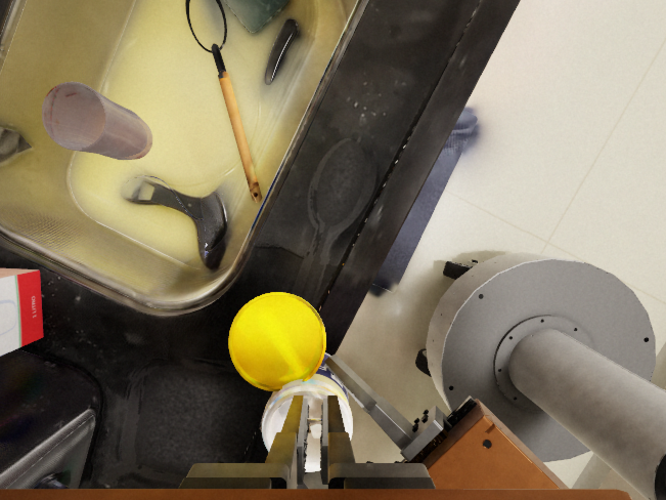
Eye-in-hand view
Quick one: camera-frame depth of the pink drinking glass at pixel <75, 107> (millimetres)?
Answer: around 439 millimetres
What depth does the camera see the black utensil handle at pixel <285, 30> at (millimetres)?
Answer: around 508 millimetres
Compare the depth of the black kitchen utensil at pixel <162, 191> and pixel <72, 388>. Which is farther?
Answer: the black kitchen utensil at pixel <162, 191>
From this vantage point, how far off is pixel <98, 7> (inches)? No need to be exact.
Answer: around 18 inches
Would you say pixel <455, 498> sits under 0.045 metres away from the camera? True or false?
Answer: false
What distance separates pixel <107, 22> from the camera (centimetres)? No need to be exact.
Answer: around 48 centimetres
